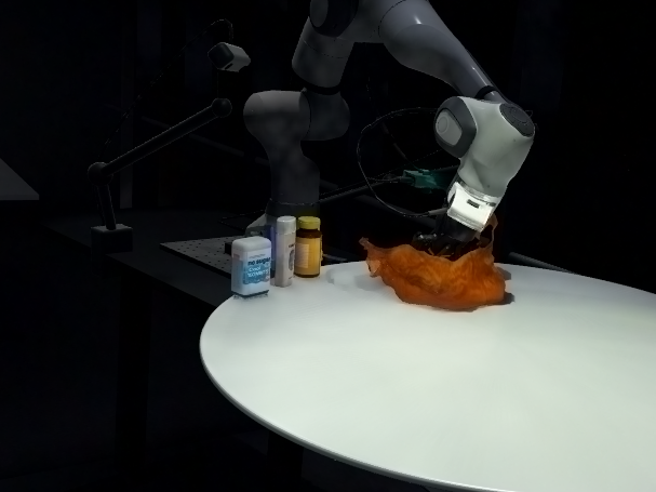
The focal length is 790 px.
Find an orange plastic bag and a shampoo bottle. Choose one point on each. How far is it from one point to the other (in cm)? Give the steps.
Orange plastic bag: pixel (442, 276), depth ≈ 131.1 cm
Shampoo bottle: pixel (283, 268), depth ≈ 138.2 cm
Gap across the image ≈ 27.4 cm
Depth gap = 138.2 - 131.1 = 7.1 cm
Straight-line distance = √(gap across the image² + depth gap²) = √(27.4² + 7.1²) = 28.3 cm
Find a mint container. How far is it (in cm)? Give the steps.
Position in the image: (250, 255)
Edges: (251, 237), (251, 297)
Span in the image = 297 - 237 = 60 px
True span ≈ 10.0 cm
Depth = focal length · true span / span in the image = 790 · 10.0 / 60 = 131.7 cm
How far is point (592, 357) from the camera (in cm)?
118.3
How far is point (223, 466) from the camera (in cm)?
285.3
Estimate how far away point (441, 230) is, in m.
1.347
